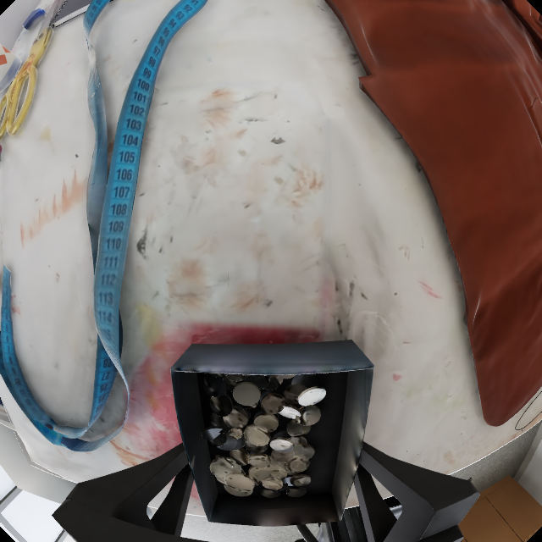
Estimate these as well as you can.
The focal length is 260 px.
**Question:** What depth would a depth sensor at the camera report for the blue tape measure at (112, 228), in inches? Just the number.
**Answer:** 4.9

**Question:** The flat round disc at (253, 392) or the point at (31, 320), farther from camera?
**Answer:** point at (31, 320)

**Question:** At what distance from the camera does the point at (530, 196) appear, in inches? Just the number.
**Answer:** 4.7

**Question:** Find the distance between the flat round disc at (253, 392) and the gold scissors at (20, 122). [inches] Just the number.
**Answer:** 11.1

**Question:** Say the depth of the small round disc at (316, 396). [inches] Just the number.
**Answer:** 4.6

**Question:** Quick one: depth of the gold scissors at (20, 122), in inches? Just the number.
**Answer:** 4.7

